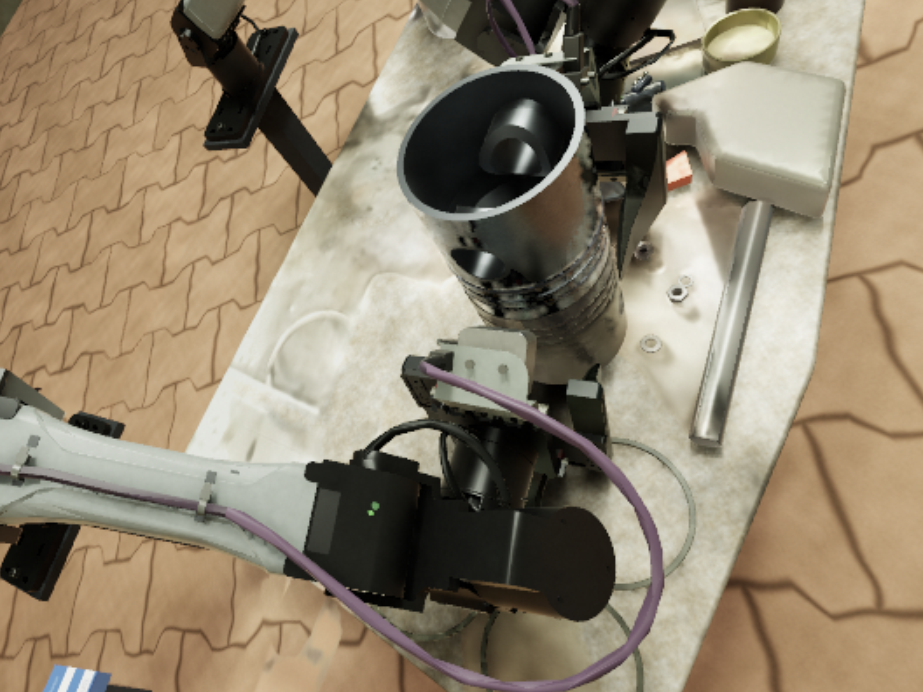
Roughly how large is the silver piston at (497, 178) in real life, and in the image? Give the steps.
Physical span ≈ 15.4 cm
Edges: (475, 73), (527, 319)
Span in pixels = √((527 - 475)² + (319 - 73)²) = 251 px
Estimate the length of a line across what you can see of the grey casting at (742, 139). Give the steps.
Physical span ≈ 10.7 cm
Edges: (732, 191), (758, 62)
Span in pixels = √((758 - 732)² + (191 - 62)²) = 132 px
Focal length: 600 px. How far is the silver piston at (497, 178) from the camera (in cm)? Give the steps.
Distance = focal length · physical span / span in pixels = 600 · 15.4 / 251 = 36.8 cm
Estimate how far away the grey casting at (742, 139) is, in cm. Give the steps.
Distance = focal length · physical span / span in pixels = 600 · 10.7 / 132 = 48.6 cm
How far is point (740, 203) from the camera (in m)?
0.496
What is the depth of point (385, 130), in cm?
72.0
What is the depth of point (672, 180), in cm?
51.7
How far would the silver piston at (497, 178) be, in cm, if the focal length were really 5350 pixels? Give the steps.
Distance = focal length · physical span / span in pixels = 5350 · 15.4 / 251 = 328.2 cm
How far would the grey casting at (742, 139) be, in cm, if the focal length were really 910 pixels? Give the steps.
Distance = focal length · physical span / span in pixels = 910 · 10.7 / 132 = 73.8 cm
